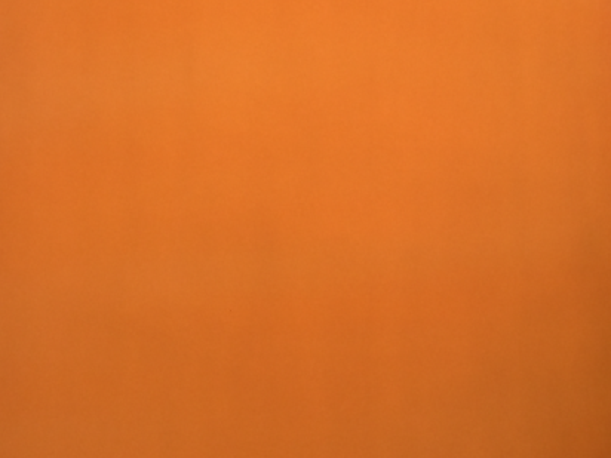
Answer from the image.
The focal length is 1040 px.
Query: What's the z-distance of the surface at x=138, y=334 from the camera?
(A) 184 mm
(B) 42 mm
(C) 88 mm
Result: (B)
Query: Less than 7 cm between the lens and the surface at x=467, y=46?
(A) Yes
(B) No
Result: (A)
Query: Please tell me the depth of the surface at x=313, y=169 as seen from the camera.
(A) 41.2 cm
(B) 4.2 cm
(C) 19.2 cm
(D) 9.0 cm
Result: (B)
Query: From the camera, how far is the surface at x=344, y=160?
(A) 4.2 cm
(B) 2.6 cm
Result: (A)
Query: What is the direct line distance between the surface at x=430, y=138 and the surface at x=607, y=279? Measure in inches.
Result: 0.4 in.
